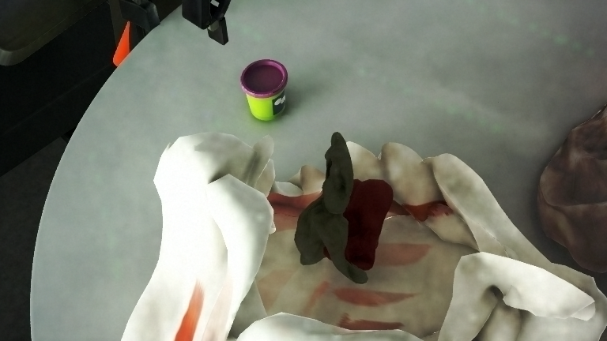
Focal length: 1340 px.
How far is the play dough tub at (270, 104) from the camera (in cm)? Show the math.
Actual size ~ 3.8 cm
Edges: (249, 108), (285, 102)
Size in pixels = sqrt((285 - 249)**2 + (108 - 102)**2) = 36 px
Depth = focal length * actual size / size in pixels = 1340 * 3.8 / 36 = 141.4 cm
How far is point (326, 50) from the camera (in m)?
1.476
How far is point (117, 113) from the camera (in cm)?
143.4
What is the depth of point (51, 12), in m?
1.444
